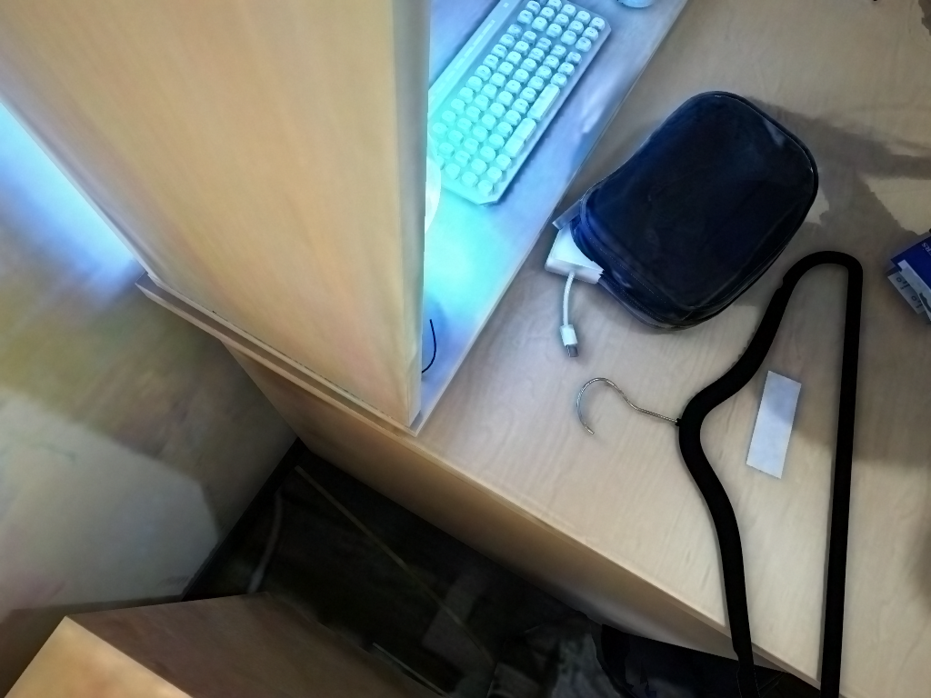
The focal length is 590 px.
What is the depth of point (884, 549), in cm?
47.4
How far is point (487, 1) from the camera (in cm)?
63.8
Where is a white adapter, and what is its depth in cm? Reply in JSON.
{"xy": [560, 256], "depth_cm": 51.8}
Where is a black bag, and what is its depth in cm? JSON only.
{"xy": [655, 234], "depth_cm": 50.1}
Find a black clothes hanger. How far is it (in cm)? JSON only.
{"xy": [688, 436], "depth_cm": 48.9}
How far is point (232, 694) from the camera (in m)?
0.479
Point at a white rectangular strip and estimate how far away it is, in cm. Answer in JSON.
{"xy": [775, 423], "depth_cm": 50.3}
